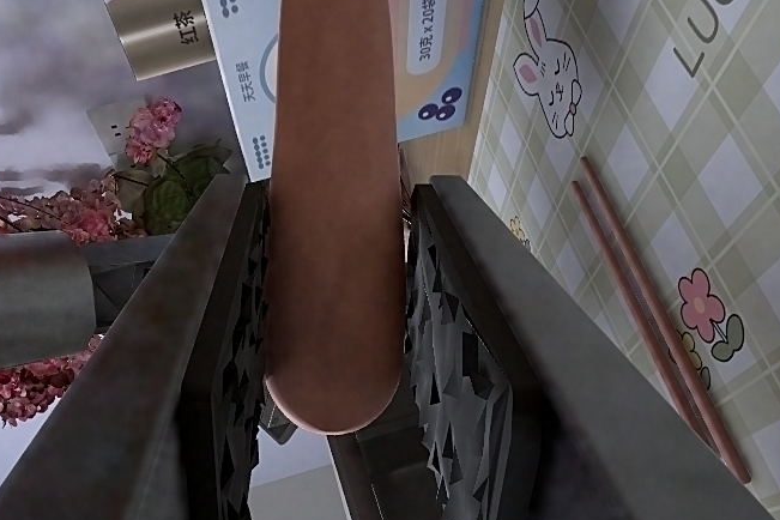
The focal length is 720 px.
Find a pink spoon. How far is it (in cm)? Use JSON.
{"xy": [349, 363], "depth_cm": 8.9}
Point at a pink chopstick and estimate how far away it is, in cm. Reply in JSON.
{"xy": [628, 291], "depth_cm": 46.2}
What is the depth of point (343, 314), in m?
0.09
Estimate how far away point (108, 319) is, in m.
0.43
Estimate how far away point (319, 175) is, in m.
0.09
